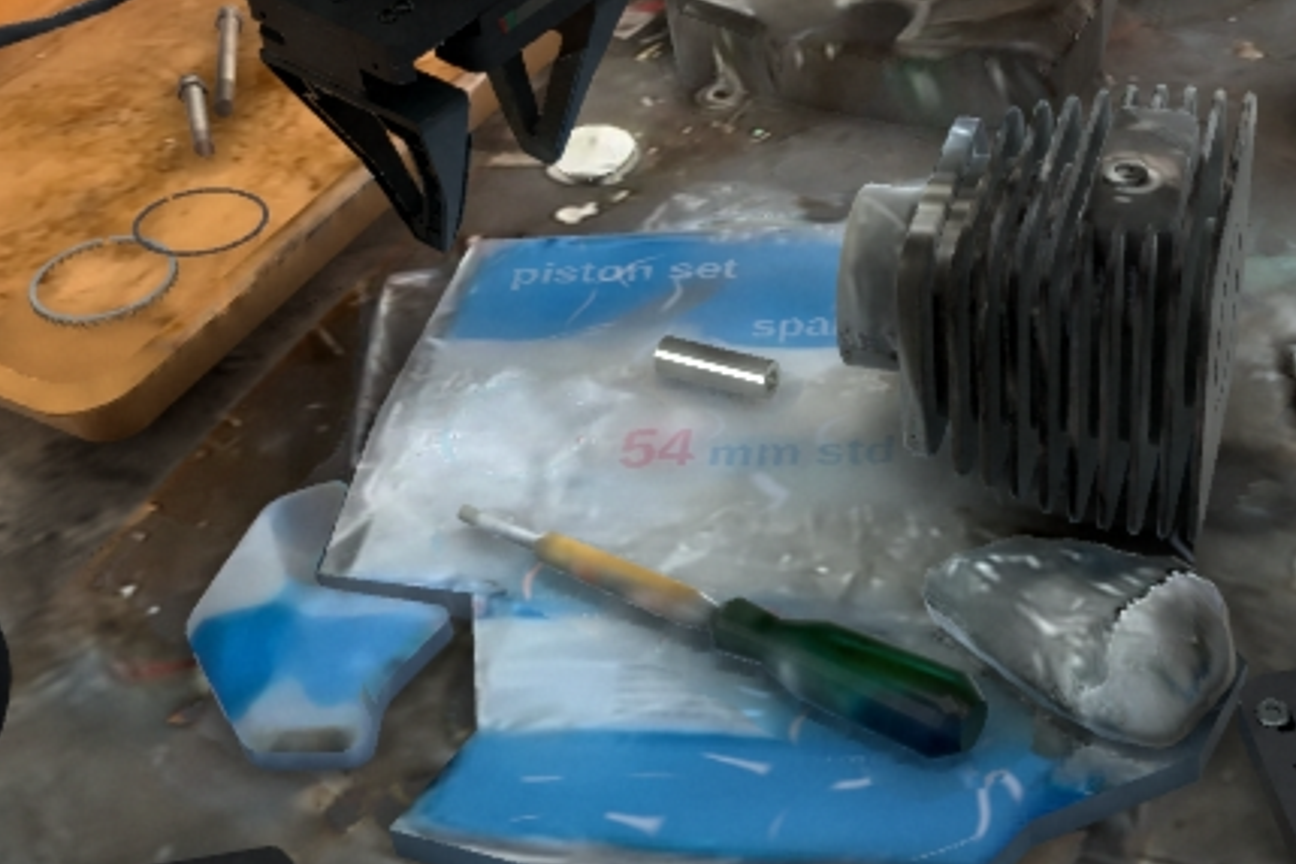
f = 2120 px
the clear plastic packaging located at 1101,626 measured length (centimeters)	9.1
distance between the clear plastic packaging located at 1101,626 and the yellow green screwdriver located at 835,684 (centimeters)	7.7
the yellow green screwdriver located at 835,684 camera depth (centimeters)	60.3
